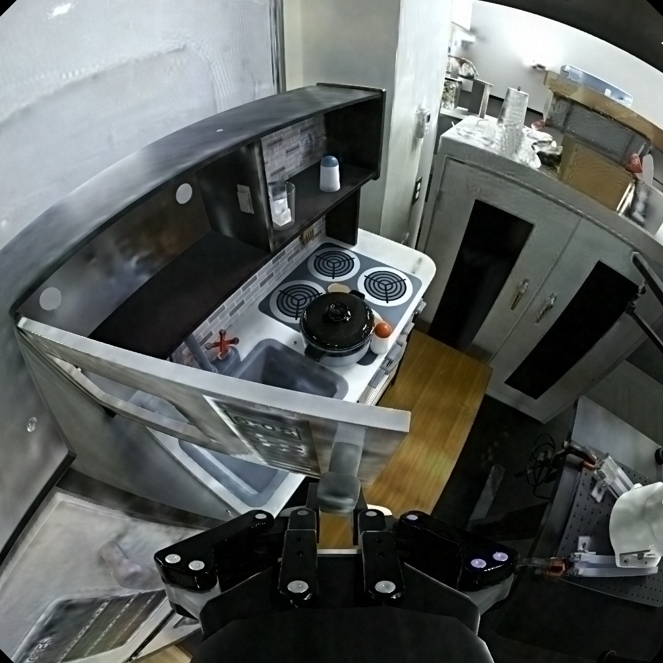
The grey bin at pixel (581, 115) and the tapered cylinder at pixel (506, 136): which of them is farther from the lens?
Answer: It's the tapered cylinder.
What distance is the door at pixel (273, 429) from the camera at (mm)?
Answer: It's about 140 millimetres away.
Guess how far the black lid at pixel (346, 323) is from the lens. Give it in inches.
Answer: Around 19 inches.
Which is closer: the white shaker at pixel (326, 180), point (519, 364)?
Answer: Looks like the white shaker at pixel (326, 180).
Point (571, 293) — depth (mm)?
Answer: 813 millimetres, roughly.
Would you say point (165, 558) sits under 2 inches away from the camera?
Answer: No
